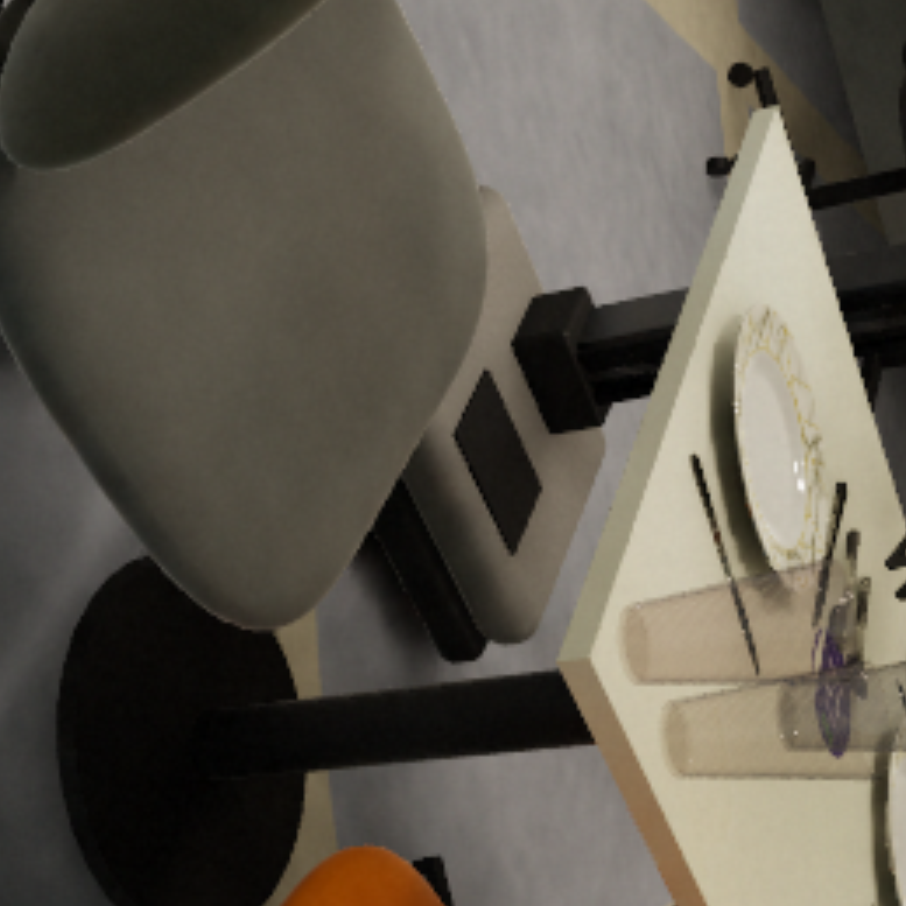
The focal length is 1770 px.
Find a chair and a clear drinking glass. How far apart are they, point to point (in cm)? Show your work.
Chair: at (257, 306), depth: about 128.1 cm
Clear drinking glass: at (708, 743), depth: about 123.9 cm
Gap across the image: about 45.2 cm
Depth gap = 128.1 - 123.9 = 4.2 cm
Straight-line distance = sqrt(gap across the image^2 + depth gap^2) = sqrt(45.2^2 + 4.2^2) = 45.4 cm
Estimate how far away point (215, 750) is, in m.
1.913
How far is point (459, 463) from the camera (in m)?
2.228
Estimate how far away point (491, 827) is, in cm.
261.7
